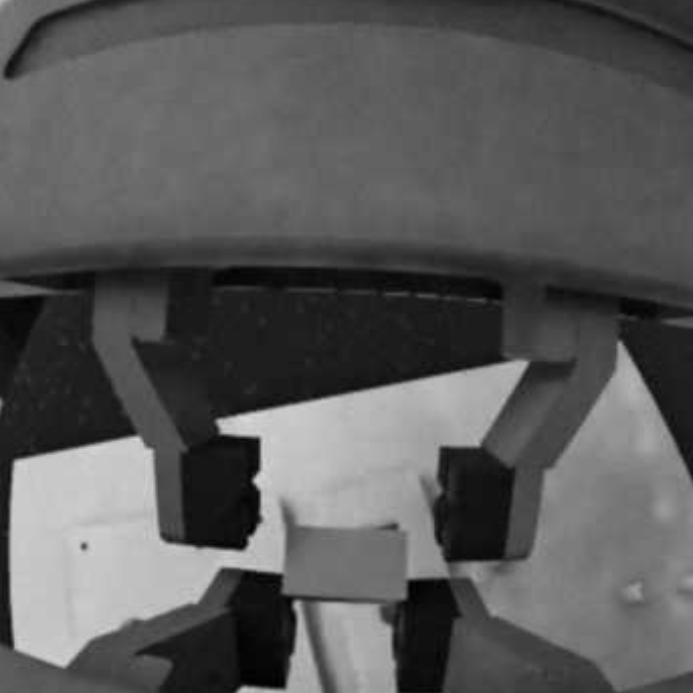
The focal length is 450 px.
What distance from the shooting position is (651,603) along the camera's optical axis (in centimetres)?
16.0

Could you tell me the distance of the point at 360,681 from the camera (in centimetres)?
14.4

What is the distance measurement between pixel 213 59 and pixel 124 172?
0.072 feet

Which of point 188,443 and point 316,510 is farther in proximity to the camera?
point 316,510

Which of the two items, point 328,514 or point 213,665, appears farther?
point 328,514

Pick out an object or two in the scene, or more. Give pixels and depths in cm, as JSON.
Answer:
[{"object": "grey rectangular plug", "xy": [340, 570], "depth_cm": 6.8}]

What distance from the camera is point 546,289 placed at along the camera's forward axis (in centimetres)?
6.3

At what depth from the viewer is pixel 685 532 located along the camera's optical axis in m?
0.180

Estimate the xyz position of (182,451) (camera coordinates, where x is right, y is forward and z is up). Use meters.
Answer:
(-0.026, 0.066, -0.016)

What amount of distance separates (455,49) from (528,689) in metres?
0.089

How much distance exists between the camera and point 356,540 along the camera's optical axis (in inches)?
2.81

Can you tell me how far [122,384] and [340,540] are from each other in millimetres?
45

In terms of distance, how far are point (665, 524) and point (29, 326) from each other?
590mm

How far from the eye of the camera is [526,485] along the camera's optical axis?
0.064m

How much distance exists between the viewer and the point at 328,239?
0.189 feet

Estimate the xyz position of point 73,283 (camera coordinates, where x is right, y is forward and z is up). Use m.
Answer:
(-0.061, 0.088, 0.015)

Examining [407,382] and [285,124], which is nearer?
[285,124]

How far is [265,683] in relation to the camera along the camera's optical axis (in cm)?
6.2
